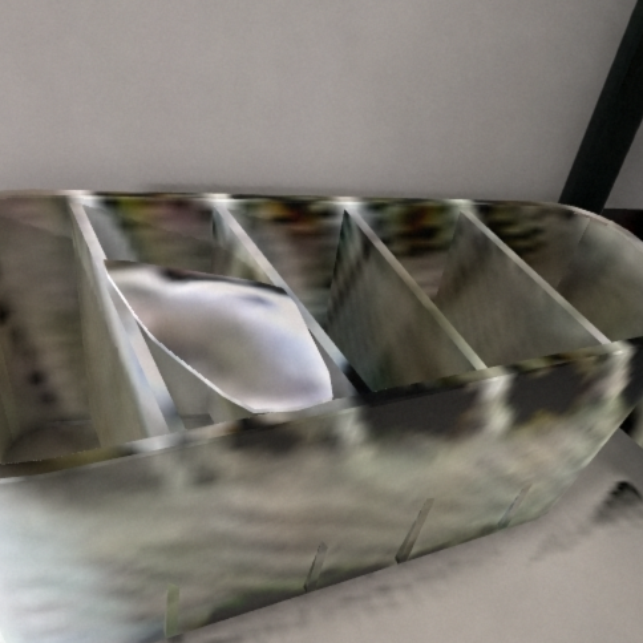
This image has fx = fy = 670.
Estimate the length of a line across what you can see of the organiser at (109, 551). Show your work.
Physical size ≈ 11.7 cm
Edge pixels: (238, 194), (361, 575)
Size in the image = √((361 − 238)² + (575 − 194)²) = 400 px
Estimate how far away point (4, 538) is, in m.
0.124
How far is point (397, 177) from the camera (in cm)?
24.3
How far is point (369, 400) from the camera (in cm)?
13.7
